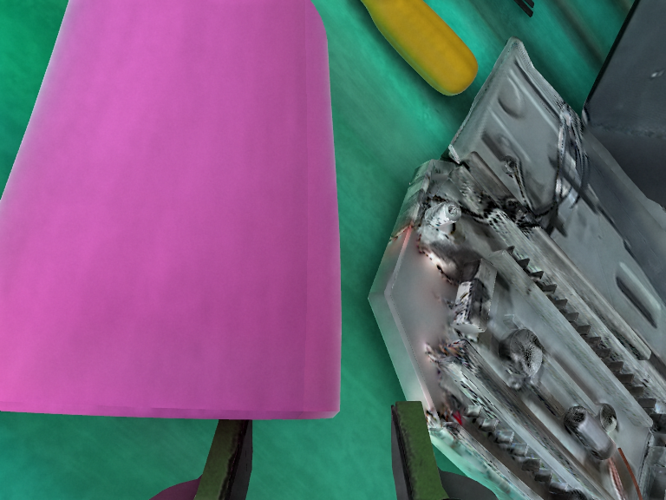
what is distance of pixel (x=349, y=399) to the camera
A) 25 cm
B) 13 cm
A)
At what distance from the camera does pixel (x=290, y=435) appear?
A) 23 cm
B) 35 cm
A)
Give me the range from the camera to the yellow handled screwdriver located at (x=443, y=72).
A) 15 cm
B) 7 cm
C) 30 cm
C)
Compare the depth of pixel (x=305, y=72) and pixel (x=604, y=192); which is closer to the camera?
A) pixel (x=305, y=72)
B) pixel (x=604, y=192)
A)
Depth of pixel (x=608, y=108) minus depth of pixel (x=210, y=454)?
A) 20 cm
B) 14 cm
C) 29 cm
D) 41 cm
A)
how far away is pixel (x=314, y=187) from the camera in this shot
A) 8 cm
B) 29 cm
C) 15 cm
C)
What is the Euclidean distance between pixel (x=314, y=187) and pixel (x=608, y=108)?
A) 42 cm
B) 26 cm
B)
